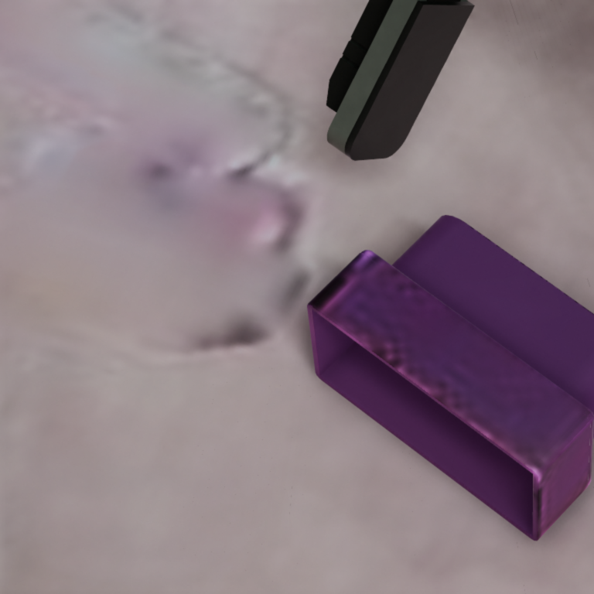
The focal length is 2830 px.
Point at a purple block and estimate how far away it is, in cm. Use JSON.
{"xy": [469, 380], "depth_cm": 58.0}
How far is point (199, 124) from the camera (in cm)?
65.5
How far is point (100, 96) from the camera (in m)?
0.66
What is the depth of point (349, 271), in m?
0.59
